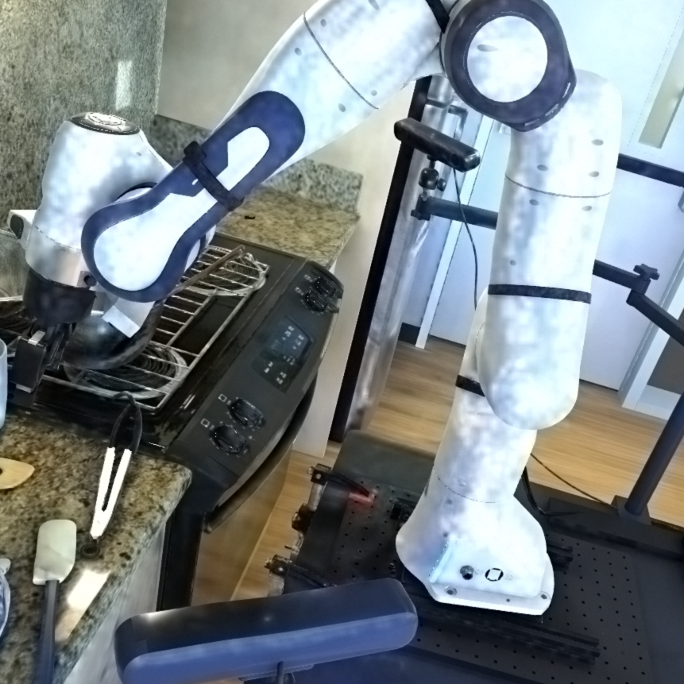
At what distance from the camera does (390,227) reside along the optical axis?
2.281 meters

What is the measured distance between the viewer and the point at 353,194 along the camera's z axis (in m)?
2.170

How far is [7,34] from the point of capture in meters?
1.484

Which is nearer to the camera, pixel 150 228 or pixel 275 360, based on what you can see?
pixel 150 228

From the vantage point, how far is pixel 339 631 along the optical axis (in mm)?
436

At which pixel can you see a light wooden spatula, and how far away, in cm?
(11, 475), 103.0 cm

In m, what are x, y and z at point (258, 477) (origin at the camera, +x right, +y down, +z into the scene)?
(-0.145, 0.238, 1.359)

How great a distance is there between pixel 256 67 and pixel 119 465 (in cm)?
137.2

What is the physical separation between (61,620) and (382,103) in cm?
64.3

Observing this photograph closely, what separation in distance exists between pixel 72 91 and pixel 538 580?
4.642ft

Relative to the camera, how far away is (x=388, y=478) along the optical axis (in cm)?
125.9

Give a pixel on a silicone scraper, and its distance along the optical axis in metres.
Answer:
[57, 562], 0.912 metres

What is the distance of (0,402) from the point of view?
107.6 cm

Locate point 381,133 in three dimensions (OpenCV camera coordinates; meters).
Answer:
(0.109, -0.551, 2.102)

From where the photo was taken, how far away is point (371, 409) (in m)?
2.703

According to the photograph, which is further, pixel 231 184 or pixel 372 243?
pixel 372 243

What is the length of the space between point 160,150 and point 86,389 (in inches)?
48.21

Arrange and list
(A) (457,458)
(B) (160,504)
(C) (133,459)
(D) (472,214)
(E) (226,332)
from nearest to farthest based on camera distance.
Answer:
(A) (457,458), (B) (160,504), (C) (133,459), (D) (472,214), (E) (226,332)

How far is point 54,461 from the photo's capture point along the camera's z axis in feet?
3.531

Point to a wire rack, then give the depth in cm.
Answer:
(208, 299), 150.7 cm
